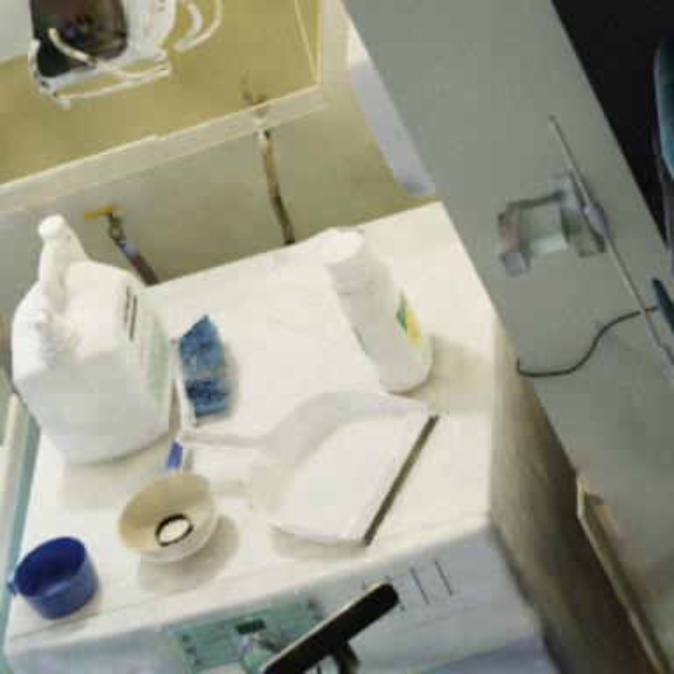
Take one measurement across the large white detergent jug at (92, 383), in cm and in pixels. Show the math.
Actual span ≈ 27.1 cm
Opposite edges: (92, 261), (92, 461)
Span in pixels = 461 − 261 = 200 px
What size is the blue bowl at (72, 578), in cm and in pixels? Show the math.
Actual span ≈ 11.2 cm
Opposite edges: (29, 607), (86, 549)
Span in pixels = √((86 − 29)² + (607 − 549)²) = 81 px
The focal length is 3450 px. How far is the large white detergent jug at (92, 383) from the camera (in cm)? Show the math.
Depth = focal length × actual span ÷ span in pixels = 3450 × 27.1 ÷ 200 = 467.5 cm
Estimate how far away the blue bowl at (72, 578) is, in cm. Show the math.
Depth = focal length × actual span ÷ span in pixels = 3450 × 11.2 ÷ 81 = 477.0 cm
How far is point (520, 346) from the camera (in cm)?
416.5
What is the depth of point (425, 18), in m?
3.841
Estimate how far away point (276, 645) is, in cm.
439.8
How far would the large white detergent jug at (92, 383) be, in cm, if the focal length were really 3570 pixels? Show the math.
Depth = focal length × actual span ÷ span in pixels = 3570 × 27.1 ÷ 200 = 483.7 cm
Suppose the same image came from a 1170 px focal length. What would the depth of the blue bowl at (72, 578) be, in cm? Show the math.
Depth = focal length × actual span ÷ span in pixels = 1170 × 11.2 ÷ 81 = 161.8 cm
